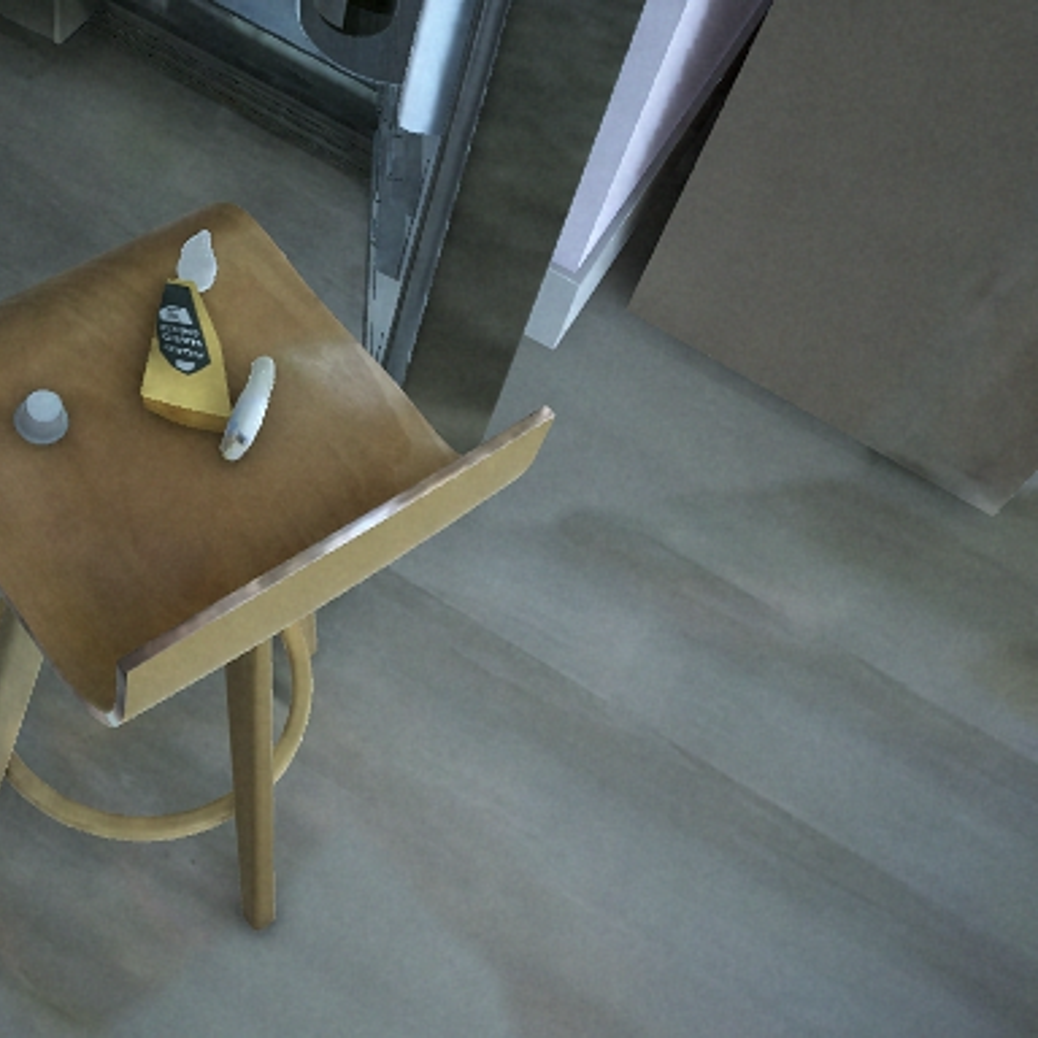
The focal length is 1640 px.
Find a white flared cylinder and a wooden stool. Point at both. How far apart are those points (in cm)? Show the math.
White flared cylinder: at (44, 409), depth ≈ 116.8 cm
Wooden stool: at (114, 604), depth ≈ 112.3 cm
Difference across the image ≈ 14.8 cm
Depth difference = 116.8 − 112.3 = 4.5 cm
Distance = √(difference across the image² + depth difference²) = √(14.8² + 4.5²) = 15.5 cm
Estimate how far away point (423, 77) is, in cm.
132.9
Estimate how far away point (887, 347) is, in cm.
192.1
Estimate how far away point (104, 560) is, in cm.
113.7
